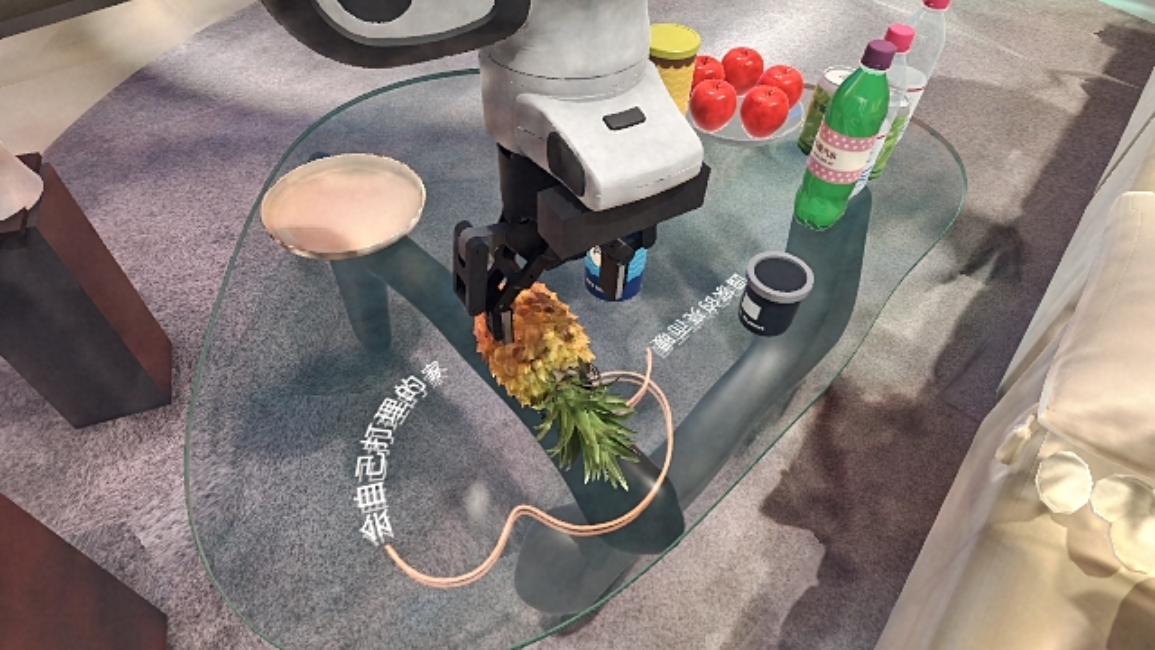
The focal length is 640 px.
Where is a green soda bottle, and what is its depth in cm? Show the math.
Pixel: (863, 105)
Edge pixels: (807, 225), (887, 41)
Span in pixels = √((887 - 807)² + (225 - 41)²) = 201 px
True span ≈ 22.6 cm
Distance from the camera = focal length · true span / span in pixels = 640 · 22.6 / 201 = 72.0 cm
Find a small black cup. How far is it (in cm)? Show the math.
Pixel: (789, 280)
Edge pixels: (751, 331), (790, 254)
Span in pixels = √((790 - 751)² + (331 - 254)²) = 86 px
True span ≈ 9.2 cm
Distance from the camera = focal length · true span / span in pixels = 640 · 9.2 / 86 = 68.5 cm
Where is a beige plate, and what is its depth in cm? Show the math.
Pixel: (363, 208)
Edge pixels: (260, 217), (425, 196)
Span in pixels = √((425 - 260)² + (217 - 196)²) = 166 px
True span ≈ 19.7 cm
Distance from the camera = focal length · true span / span in pixels = 640 · 19.7 / 166 = 76.0 cm
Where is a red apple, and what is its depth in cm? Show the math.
Pixel: (719, 98)
Edge pixels: (712, 79), (712, 131)
Span in pixels = 131 - 79 = 52 px
True span ≈ 7.3 cm
Distance from the camera = focal length · true span / span in pixels = 640 · 7.3 / 52 = 89.8 cm
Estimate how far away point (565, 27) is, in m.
0.286
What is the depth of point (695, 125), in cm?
96.5
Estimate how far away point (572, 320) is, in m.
0.606
